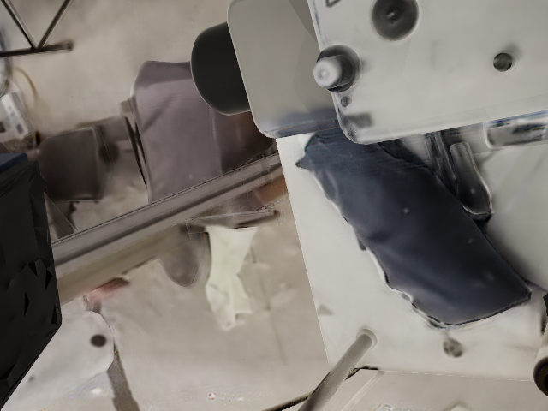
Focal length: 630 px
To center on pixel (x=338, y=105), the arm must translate right.
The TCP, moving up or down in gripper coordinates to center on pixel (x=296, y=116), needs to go 4.0 centimetres down.
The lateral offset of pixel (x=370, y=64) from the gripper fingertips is 4.5 centimetres to the right.
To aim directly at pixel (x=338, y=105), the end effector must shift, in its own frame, down.
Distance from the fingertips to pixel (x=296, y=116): 34.7 centimetres.
